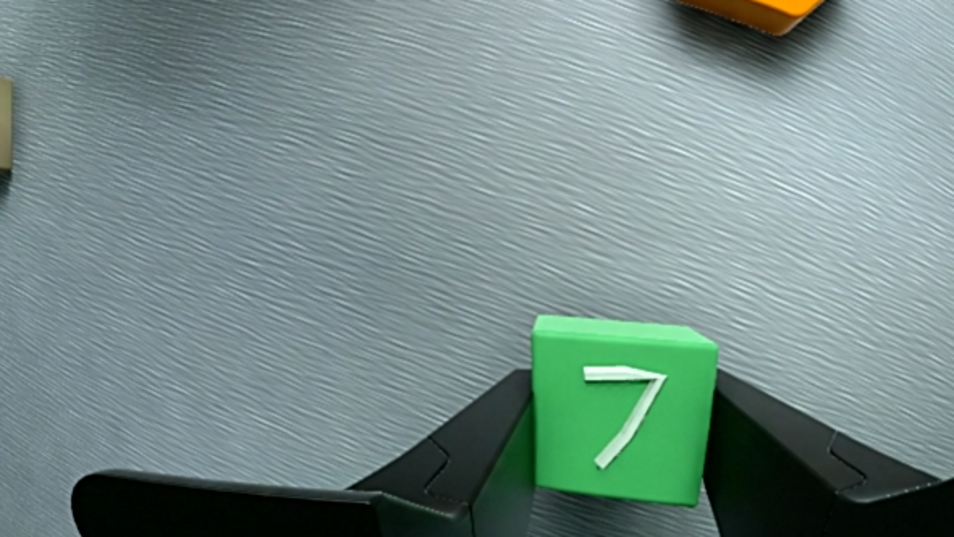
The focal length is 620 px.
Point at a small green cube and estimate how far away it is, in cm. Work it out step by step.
Position in the image: (610, 376)
Edges: (533, 398), (709, 419)
Span in the image = √((709 - 533)² + (419 - 398)²) = 177 px
Actual span ≈ 2.8 cm
Depth = focal length × actual span / span in the image = 620 × 2.8 / 177 = 9.8 cm
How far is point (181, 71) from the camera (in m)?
0.14
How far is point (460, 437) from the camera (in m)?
0.08
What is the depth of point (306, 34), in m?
0.13
